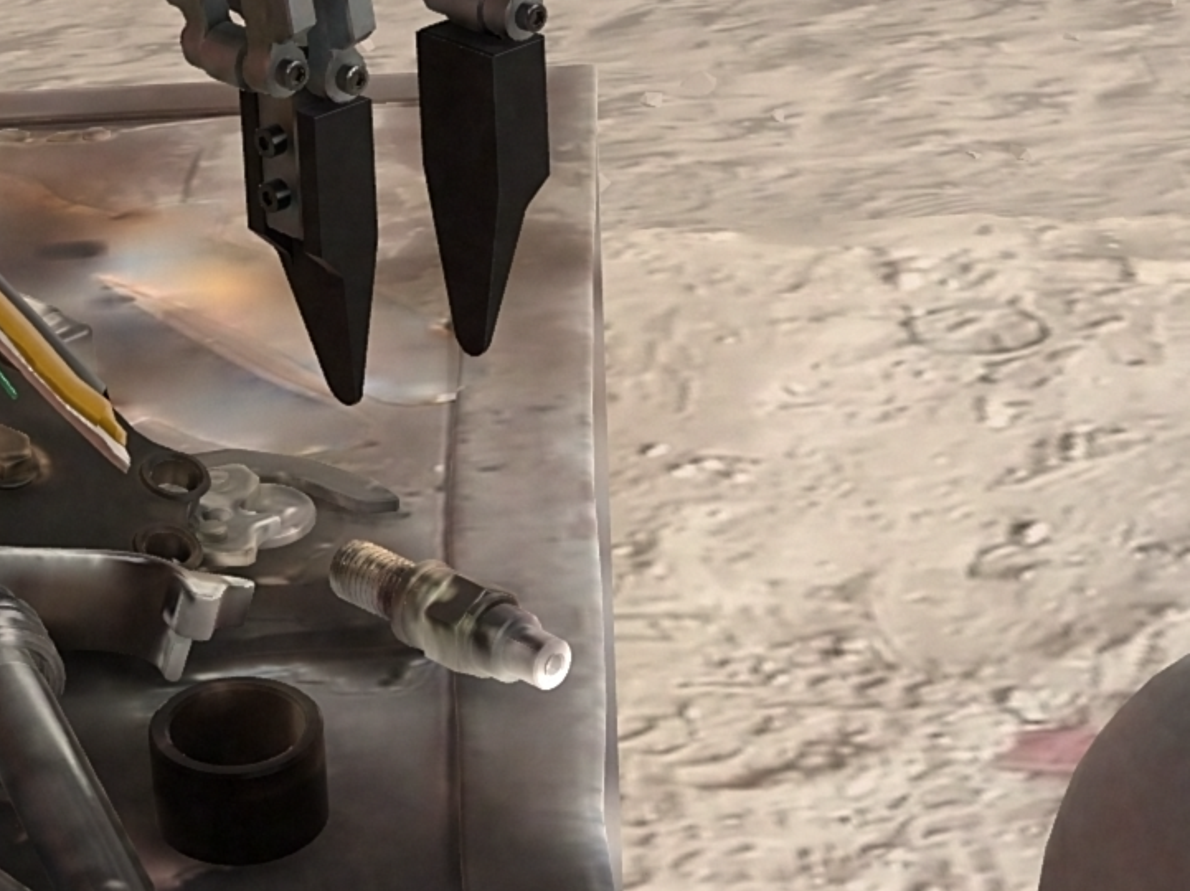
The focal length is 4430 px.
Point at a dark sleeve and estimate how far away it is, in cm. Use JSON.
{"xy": [255, 776], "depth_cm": 74.2}
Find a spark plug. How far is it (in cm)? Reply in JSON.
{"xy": [439, 601], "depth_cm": 79.6}
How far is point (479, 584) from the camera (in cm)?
79.4
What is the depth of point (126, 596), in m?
0.804
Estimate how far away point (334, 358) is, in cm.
77.3
